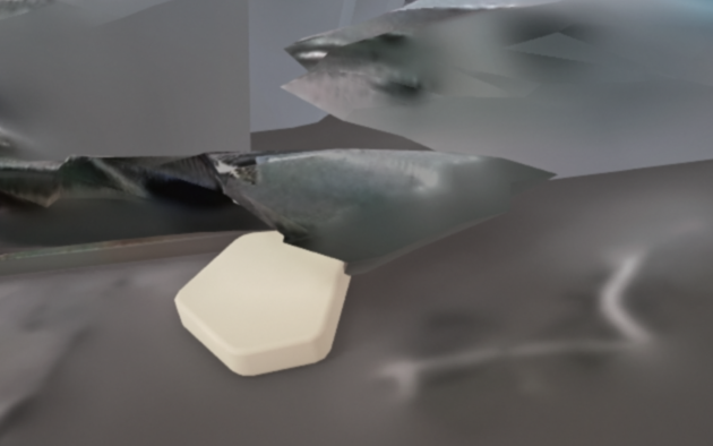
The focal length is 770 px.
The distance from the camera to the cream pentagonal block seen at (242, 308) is 58.8cm.
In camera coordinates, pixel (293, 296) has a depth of 59.2cm.
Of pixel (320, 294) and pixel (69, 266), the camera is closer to pixel (320, 294).
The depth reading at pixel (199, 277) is 62.4cm.
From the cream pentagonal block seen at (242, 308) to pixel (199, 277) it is 5.8cm.
